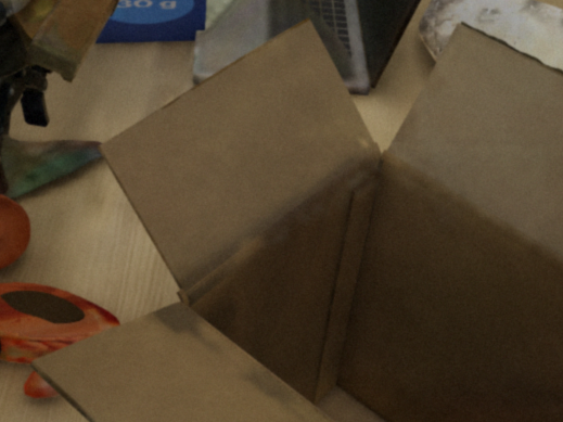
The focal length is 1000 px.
what's the real distance the surface at (466, 267) to the surface at (305, 106) Answer: about 16.0 centimetres
farther from camera: the surface at (251, 40) or the surface at (466, 267)? Answer: the surface at (251, 40)
What is the depth value of the surface at (290, 85)? Answer: about 65.6 centimetres
Compute the depth of the surface at (305, 106) in camera coordinates. Answer: about 66.0 centimetres
What depth would a depth sensor at the camera report for the surface at (466, 58)? Answer: about 67.2 centimetres
How far does the surface at (523, 322) lie from the point of view of this shot? Answer: about 67.9 centimetres
I need the actual distance from the surface at (466, 58) to the surface at (311, 123), not the on-screen one. Answer: about 11.6 centimetres
